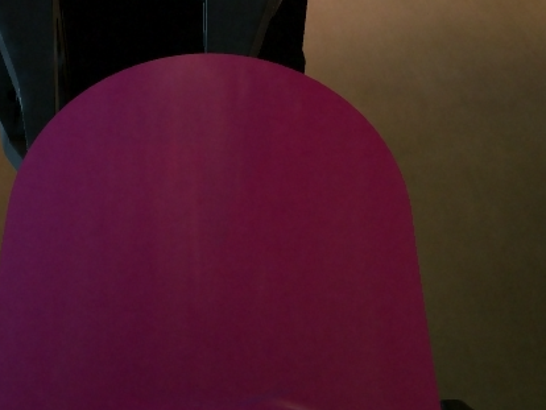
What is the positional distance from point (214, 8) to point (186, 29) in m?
0.059

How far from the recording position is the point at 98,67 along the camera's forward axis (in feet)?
0.836

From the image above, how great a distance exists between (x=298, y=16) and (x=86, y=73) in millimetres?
68

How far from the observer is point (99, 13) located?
243 millimetres

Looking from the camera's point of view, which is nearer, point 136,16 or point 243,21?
point 243,21

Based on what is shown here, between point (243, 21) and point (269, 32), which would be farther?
point (269, 32)

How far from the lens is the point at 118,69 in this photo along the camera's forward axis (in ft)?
0.839

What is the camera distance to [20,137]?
222 millimetres

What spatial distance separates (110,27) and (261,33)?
0.067 meters

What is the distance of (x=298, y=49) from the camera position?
257 mm

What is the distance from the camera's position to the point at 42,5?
188mm

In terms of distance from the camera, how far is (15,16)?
0.610ft

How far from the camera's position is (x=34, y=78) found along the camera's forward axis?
0.586ft

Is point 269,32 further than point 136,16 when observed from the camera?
No

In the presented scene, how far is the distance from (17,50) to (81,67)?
73 mm

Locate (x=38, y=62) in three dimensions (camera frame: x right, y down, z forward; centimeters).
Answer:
(-5.1, -3.1, 18.1)

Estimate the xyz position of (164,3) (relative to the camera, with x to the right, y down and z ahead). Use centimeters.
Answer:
(-3.2, -5.9, 24.3)

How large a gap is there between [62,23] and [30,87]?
49 millimetres

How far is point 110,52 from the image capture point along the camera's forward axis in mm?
252

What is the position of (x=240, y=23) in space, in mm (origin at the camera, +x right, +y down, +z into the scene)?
(-7, -42, 192)

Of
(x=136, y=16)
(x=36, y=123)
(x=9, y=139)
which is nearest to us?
(x=36, y=123)

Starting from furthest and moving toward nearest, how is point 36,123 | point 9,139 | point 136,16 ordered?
1. point 136,16
2. point 9,139
3. point 36,123

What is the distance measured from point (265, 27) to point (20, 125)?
73 millimetres
